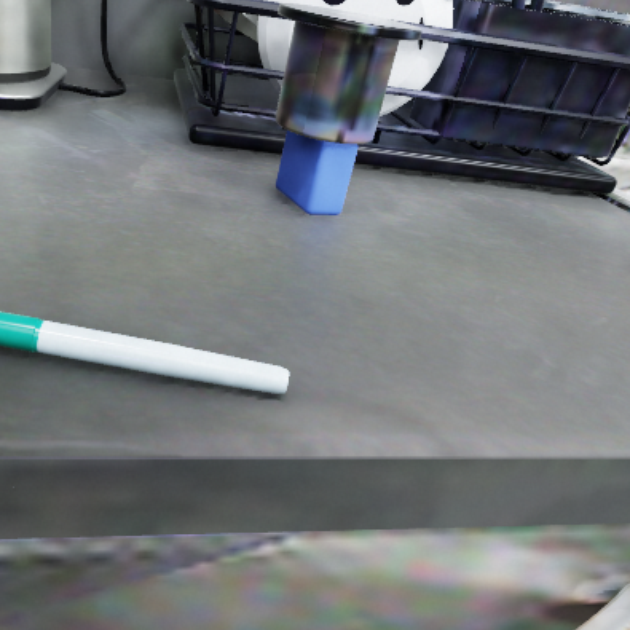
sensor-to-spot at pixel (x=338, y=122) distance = 0.41 m
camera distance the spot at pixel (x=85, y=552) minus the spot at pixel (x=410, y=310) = -0.09 m
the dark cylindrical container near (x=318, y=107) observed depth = 0.41 m
